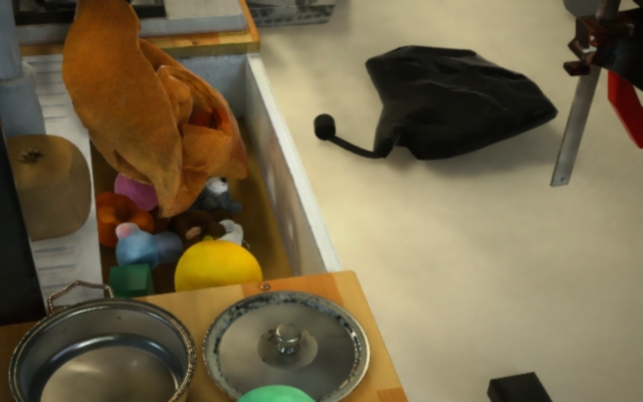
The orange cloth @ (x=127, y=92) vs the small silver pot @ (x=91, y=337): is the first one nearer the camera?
No
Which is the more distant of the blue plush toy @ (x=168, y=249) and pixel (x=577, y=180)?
Pixel (x=577, y=180)
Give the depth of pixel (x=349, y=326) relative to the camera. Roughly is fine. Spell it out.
Fifty-nine centimetres
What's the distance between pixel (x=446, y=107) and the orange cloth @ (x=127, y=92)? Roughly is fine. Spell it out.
One hundred eight centimetres
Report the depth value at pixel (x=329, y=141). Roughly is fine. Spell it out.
One hundred seventy-eight centimetres
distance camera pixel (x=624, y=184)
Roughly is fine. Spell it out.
One hundred seventy-two centimetres
